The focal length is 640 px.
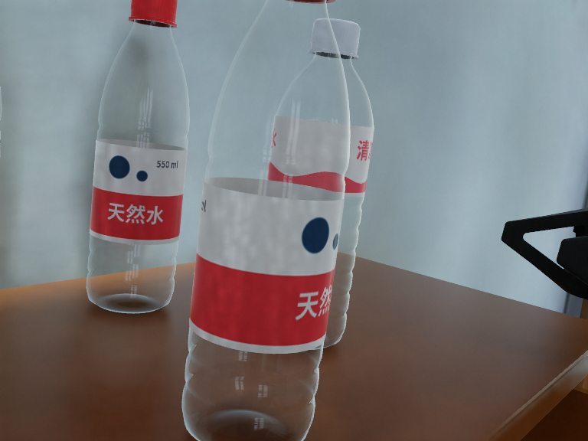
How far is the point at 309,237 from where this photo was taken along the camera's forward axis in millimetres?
263

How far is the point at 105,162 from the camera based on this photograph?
0.43 m

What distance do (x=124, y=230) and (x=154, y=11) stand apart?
149mm

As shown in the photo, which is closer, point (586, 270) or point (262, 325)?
point (262, 325)

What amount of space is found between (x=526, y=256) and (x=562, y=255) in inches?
3.74

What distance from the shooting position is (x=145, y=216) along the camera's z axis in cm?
43.2

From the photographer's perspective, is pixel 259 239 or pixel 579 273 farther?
pixel 579 273

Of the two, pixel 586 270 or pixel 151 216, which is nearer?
pixel 586 270

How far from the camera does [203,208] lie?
0.28m

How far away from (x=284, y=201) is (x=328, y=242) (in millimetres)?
30

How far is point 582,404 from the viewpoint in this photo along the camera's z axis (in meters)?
0.54

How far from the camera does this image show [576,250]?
0.37 metres

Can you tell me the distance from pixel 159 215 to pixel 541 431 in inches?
15.31

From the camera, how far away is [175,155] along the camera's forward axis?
1.437ft

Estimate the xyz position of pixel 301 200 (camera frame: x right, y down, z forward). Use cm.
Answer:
(0.3, -0.8, 25.8)

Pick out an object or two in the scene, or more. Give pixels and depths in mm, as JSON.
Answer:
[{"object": "red cap water bottle", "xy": [123, 242], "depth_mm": 432}, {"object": "clear water bottle", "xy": [260, 144], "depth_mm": 253}]

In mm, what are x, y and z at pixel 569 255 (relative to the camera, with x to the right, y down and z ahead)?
(160, 20, 368)

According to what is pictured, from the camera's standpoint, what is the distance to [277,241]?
0.26 m
